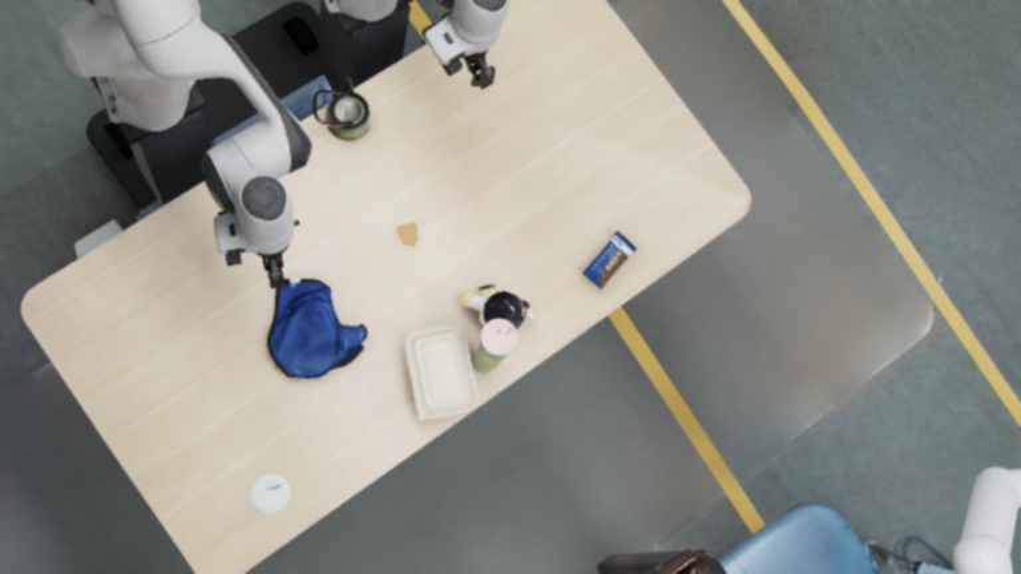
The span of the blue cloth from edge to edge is 19 centimeters.
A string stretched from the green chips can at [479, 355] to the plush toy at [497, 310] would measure 9 centimeters.
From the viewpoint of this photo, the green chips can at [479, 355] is 241 centimeters away.
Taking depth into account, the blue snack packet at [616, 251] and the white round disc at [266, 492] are 85 centimeters apart.
